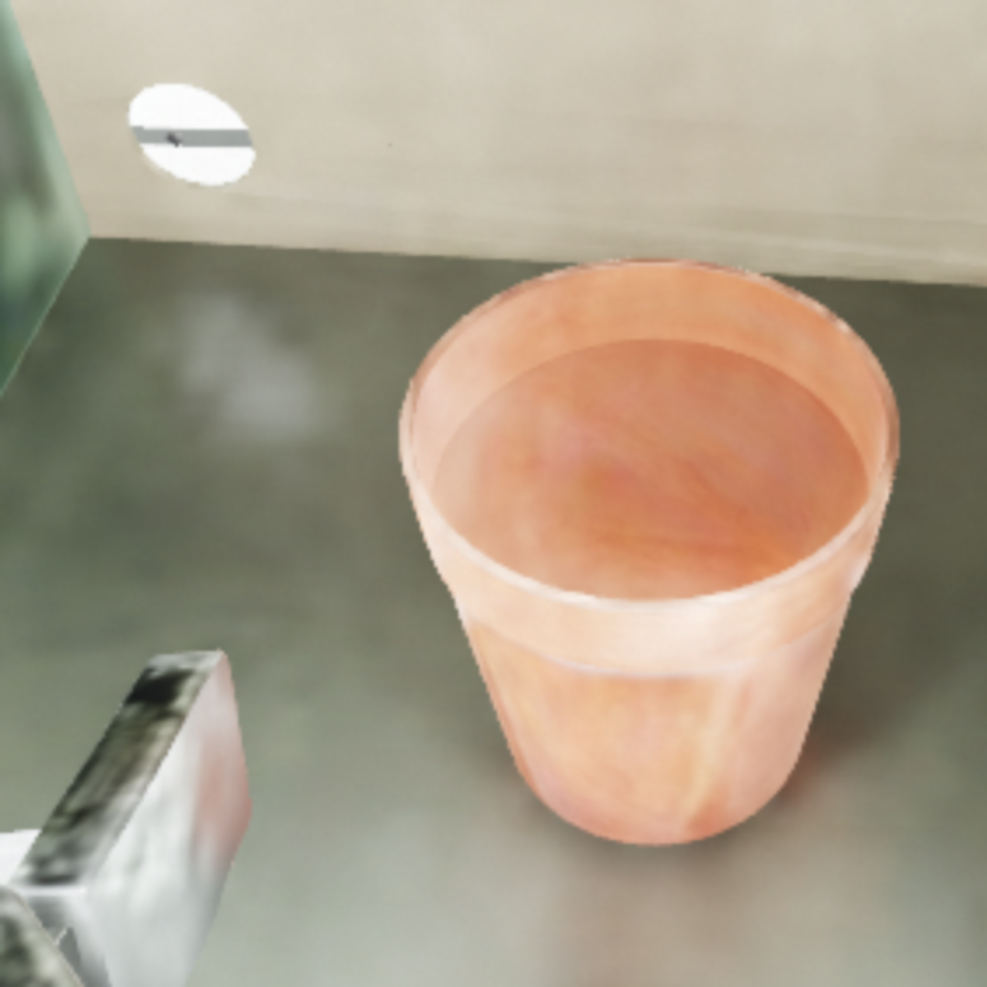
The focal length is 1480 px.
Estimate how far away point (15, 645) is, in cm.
29.4
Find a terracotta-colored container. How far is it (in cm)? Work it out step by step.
Location: (691, 404)
Endpoints: (577, 266), (786, 780)
Size in pixels = √((786 − 577)² + (780 − 266)²) = 555 px
Physical size ≈ 9.7 cm
Distance = focal length × physical size / size in pixels = 1480 × 9.7 / 555 = 25.9 cm
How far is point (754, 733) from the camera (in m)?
0.238
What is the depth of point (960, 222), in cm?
36.1
